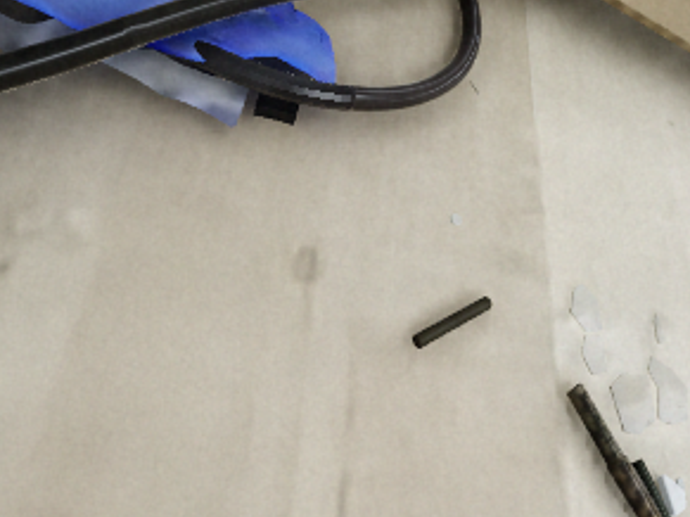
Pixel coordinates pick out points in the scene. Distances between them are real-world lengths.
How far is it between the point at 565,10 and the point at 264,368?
0.15 meters

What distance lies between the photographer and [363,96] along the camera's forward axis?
145mm

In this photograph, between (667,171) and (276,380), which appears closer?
(276,380)

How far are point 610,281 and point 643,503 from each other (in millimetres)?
52

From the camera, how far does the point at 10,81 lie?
0.383ft

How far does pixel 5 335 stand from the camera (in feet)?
0.39

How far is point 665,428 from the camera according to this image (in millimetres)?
141

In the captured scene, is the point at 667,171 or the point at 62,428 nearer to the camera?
the point at 62,428

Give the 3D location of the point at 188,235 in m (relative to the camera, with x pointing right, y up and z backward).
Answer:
(-0.028, 0.005, -0.133)

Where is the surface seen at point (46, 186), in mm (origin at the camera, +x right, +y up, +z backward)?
(-52, 14, -130)

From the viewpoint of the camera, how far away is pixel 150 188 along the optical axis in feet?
0.44

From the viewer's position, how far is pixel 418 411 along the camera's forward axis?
12.9cm

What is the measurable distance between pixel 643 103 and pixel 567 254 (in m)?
0.07

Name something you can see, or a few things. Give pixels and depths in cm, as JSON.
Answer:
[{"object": "black cable", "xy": [176, 17], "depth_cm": 12.7}]

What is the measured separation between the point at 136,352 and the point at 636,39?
18.0 cm

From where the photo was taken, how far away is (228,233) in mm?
135

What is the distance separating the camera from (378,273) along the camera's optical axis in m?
0.14
